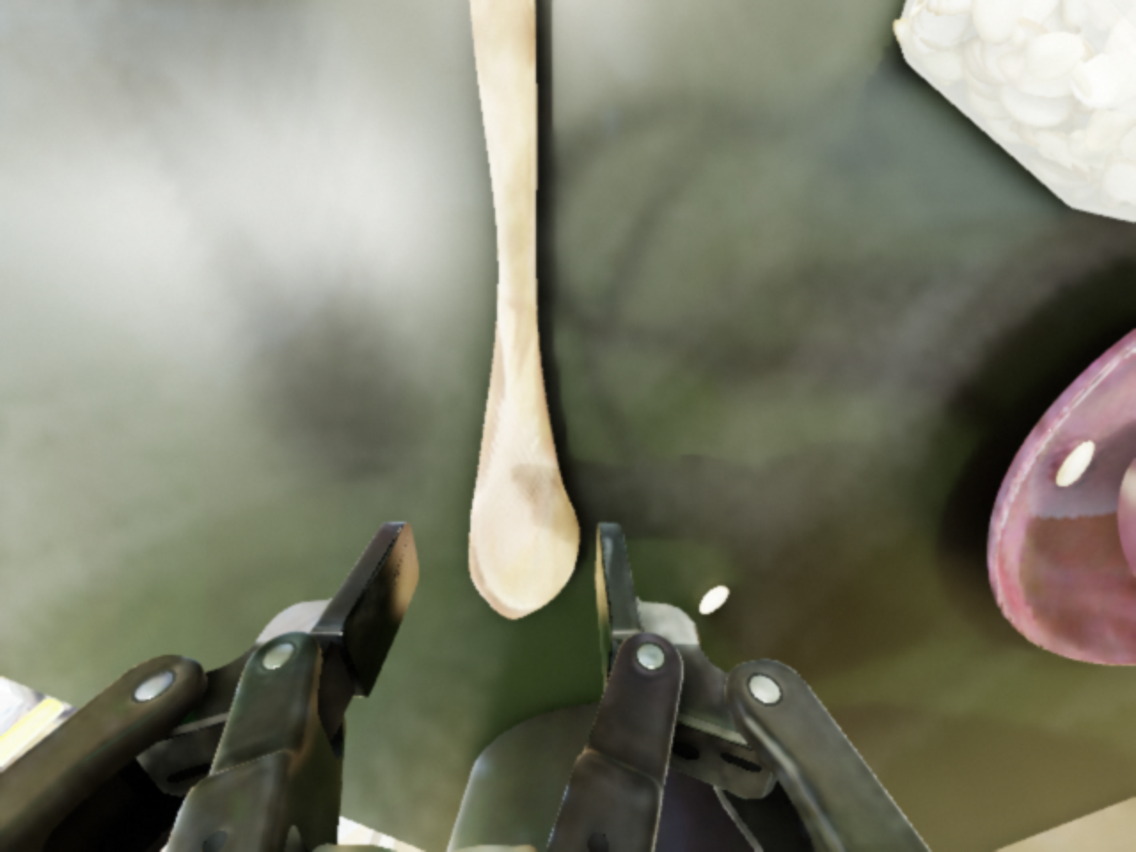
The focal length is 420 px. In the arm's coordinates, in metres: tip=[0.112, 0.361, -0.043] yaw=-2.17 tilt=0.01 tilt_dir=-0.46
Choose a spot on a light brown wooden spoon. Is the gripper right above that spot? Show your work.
Light brown wooden spoon: pixel (533, 538)
Spot straight below the gripper: (520, 469)
Error right in the image ≈ 0.003 m
Error up in the image ≈ -0.038 m
Image right, in the arm's axes = (cos(yaw), sin(yaw)) = (cos(-2.17), sin(-2.17)) = (-0.564, -0.826)
Image up, in the arm's axes = (-sin(yaw), cos(yaw)) = (0.826, -0.564)
Move = error right × image right + error up × image up = 0.003 × (-0.564, -0.826) + (-0.038) × (0.826, -0.564) = (-0.033, 0.019) m
Target = tip + move = (0.112, 0.361) + (-0.033, 0.019) = (0.079, 0.380) m
Distance to move = √((-0.033)² + 0.019²) = 0.038 m
Lined up (within 0.02 m)? 0.038 ≥ 0.02, so no
